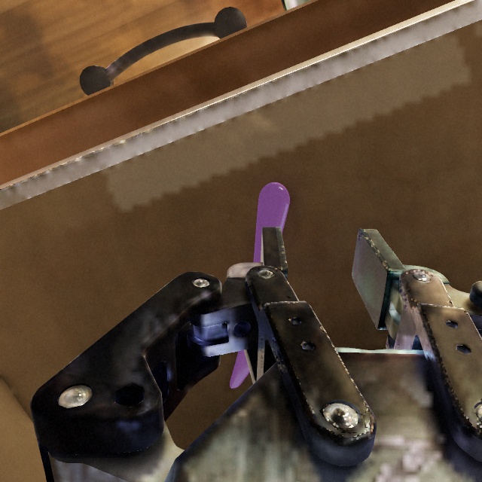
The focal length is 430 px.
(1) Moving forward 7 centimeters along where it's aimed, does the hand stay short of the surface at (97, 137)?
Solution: nope
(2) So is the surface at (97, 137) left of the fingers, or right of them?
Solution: left
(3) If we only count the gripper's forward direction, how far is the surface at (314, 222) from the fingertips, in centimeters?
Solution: 13.4 centimeters
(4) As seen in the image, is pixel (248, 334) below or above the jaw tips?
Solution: below
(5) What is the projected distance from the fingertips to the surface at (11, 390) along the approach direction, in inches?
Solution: 5.3 inches
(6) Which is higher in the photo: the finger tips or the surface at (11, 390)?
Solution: the finger tips
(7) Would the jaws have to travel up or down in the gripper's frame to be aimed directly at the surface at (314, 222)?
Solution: down
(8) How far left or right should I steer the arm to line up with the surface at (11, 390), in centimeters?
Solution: 22.8 centimeters to the left
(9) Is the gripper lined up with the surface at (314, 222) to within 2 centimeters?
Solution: nope
